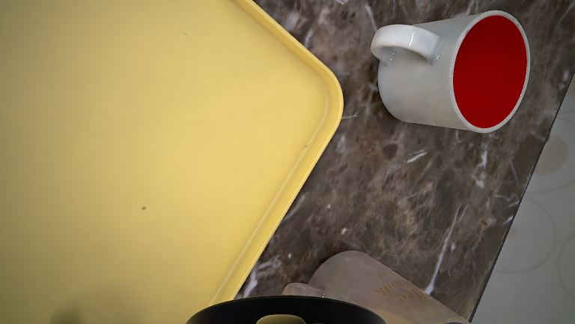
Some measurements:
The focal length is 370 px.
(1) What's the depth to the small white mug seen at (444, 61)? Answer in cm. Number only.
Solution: 24.8
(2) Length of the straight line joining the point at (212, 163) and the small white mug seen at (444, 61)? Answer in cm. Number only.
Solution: 17.7
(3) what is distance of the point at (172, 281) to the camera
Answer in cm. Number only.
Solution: 27.2
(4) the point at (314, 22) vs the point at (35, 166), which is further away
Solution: point at (314, 22)
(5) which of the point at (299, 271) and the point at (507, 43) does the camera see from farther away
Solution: point at (299, 271)
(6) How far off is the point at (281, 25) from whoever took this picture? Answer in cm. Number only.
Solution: 27.2
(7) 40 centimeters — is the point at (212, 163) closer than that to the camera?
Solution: yes
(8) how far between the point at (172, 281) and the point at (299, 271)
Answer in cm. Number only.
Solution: 11.1
